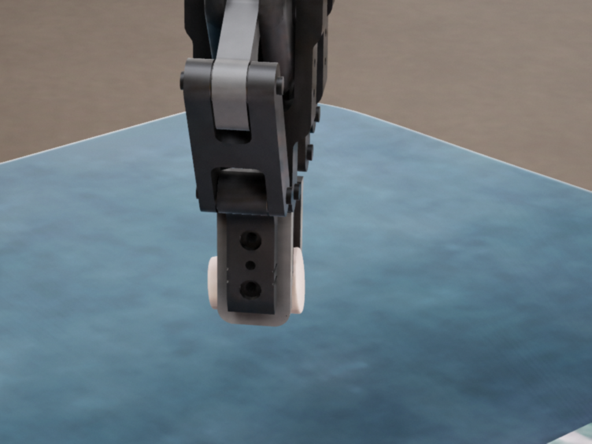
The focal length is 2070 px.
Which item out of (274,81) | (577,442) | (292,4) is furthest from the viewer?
(577,442)

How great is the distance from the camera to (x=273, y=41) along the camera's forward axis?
563mm

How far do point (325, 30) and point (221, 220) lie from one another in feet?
0.211

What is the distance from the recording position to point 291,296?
618 millimetres

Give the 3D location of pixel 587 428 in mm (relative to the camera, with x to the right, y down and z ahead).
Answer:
(94, 67, 669)

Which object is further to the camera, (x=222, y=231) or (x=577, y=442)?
(x=577, y=442)

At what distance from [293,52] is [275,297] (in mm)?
76

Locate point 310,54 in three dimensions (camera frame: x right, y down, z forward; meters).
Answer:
(0.004, -0.047, 0.580)

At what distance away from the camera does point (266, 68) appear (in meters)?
0.540

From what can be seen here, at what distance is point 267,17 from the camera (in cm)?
55.4

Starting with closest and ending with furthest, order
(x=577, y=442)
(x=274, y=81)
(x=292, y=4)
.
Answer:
(x=274, y=81) < (x=292, y=4) < (x=577, y=442)

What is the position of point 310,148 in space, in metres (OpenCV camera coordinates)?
(0.004, -0.022, 0.628)

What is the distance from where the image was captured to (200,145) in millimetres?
559

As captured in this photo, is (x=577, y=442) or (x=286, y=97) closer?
(x=286, y=97)

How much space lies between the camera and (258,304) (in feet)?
2.006

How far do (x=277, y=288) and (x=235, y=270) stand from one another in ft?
0.052

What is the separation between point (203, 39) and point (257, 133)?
0.044m

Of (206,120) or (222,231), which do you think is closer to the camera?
(206,120)

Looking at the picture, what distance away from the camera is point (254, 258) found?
60.5 cm

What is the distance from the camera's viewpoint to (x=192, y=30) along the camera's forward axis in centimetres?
58.2

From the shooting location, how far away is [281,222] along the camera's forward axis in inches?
23.89

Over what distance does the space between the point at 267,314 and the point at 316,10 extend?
98 millimetres
